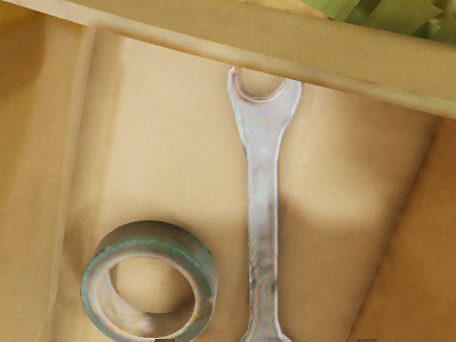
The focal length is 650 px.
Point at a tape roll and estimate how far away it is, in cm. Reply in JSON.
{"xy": [95, 297], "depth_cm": 25.0}
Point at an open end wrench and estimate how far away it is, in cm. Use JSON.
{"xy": [259, 132], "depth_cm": 23.3}
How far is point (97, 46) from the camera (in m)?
0.225
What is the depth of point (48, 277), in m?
0.251
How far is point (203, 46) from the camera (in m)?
0.129
